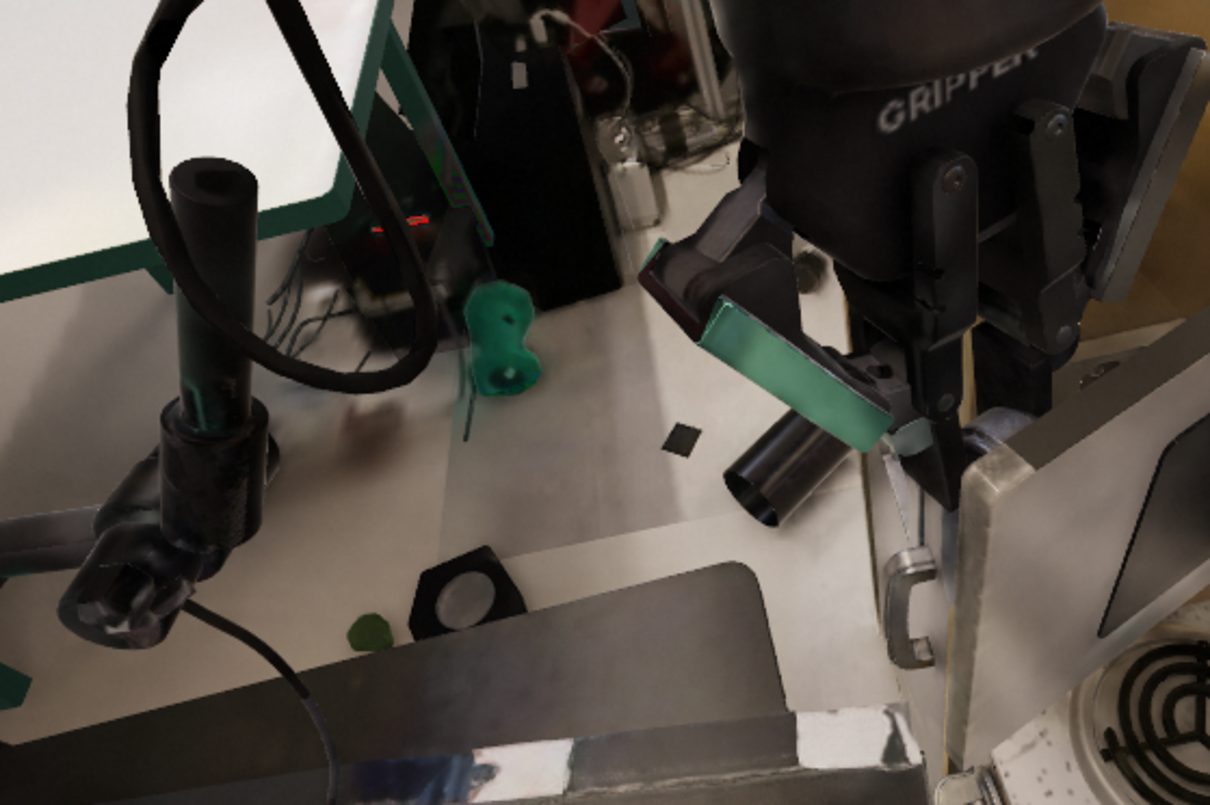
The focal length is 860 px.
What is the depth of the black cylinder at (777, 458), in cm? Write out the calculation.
Physical size ≈ 10.7 cm
Edges: (758, 439), (811, 492)
Size in pixels = √((811 - 758)² + (492 - 439)²) = 75 px
Depth = focal length × physical size / size in pixels = 860 × 10.7 / 75 = 122.7 cm
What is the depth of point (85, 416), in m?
1.730
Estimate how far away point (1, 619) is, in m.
1.427
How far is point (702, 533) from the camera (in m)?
1.293
